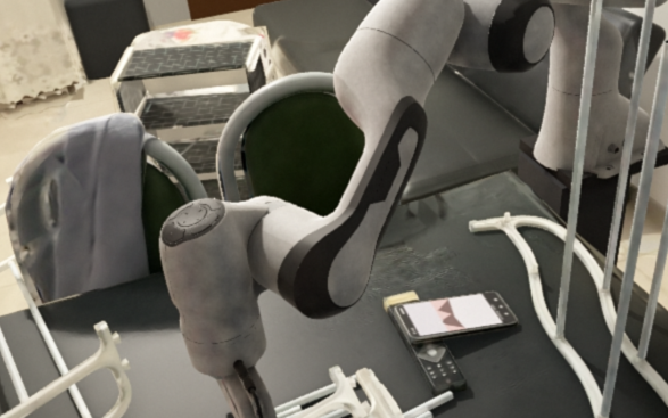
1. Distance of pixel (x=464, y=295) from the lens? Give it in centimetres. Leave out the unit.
101.2
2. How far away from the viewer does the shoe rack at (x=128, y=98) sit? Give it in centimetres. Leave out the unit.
204.8
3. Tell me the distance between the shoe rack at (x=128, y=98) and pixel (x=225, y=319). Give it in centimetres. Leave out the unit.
146.9
